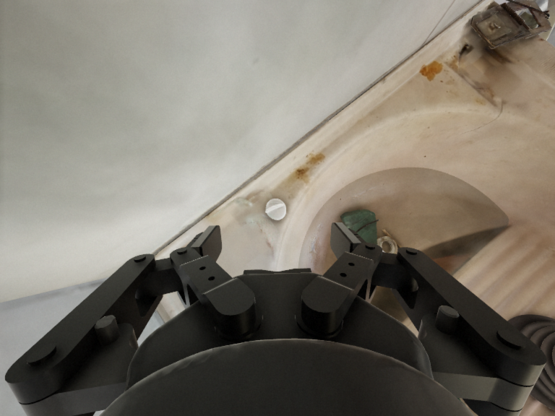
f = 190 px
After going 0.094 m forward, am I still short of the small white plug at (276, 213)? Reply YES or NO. NO
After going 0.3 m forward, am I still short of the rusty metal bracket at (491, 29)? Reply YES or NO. NO
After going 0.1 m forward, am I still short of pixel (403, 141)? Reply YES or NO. YES
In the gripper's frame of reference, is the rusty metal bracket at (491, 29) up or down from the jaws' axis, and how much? 0.216 m up
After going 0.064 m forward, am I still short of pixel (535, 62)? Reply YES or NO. YES
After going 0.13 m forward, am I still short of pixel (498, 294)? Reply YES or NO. NO
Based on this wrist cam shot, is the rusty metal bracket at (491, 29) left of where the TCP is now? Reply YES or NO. NO
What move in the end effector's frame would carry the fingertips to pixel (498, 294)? 0.349 m right, 0.152 m down and 0.100 m forward
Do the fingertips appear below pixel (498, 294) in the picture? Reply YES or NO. NO
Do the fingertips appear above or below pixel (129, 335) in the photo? above
